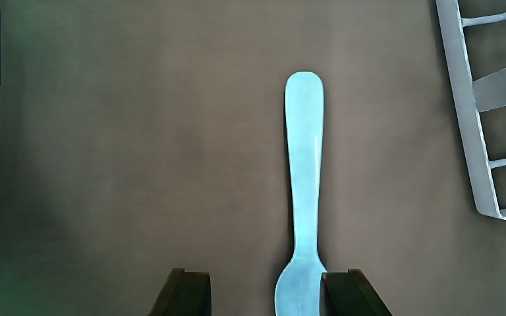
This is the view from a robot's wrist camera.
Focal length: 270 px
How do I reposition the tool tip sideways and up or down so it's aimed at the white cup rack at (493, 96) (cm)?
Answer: right: 11.1 cm, then up: 7.9 cm
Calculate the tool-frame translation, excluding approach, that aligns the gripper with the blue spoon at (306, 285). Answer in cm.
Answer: right: 2.6 cm, then down: 2.7 cm
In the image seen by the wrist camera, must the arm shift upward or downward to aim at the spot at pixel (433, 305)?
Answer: down
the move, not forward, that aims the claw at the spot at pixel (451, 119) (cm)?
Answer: right: 11.0 cm, then up: 6.8 cm
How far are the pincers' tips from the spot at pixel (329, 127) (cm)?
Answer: 9.6 cm
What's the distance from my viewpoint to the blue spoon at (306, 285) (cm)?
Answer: 15.5 cm
